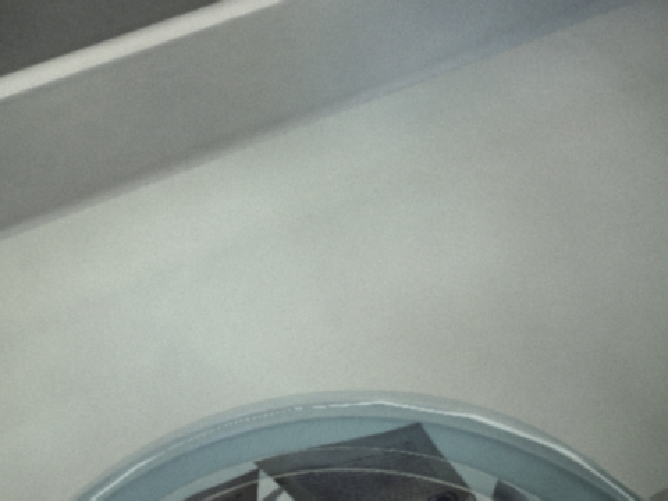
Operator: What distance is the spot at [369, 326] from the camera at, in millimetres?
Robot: Estimated at 560 mm.
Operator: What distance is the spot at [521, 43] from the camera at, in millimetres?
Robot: Estimated at 728 mm.
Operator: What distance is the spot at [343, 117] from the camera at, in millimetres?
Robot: Estimated at 686 mm.
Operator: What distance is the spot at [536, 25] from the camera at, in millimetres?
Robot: Estimated at 724 mm.
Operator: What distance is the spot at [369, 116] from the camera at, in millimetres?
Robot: Estimated at 685 mm.
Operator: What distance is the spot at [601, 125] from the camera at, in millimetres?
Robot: Estimated at 662 mm.
